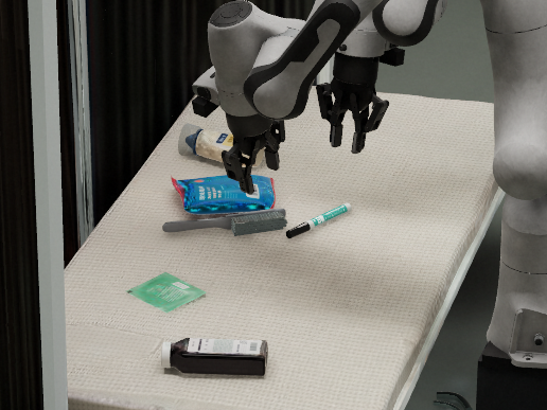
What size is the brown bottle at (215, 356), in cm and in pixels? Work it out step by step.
Physical size ≈ 14.8 cm
Edge pixels: (169, 355), (266, 358)
Apparent size = √((266 − 169)² + (358 − 355)²) = 97 px
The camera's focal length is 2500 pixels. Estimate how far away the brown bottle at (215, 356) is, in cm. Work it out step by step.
Distance = focal length × physical size ÷ apparent size = 2500 × 14.8 ÷ 97 = 381.4 cm
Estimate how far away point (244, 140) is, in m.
4.002
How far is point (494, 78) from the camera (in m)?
3.667
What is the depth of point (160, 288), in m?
4.002
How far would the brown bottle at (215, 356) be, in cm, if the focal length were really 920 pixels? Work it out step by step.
Distance = focal length × physical size ÷ apparent size = 920 × 14.8 ÷ 97 = 140.4 cm
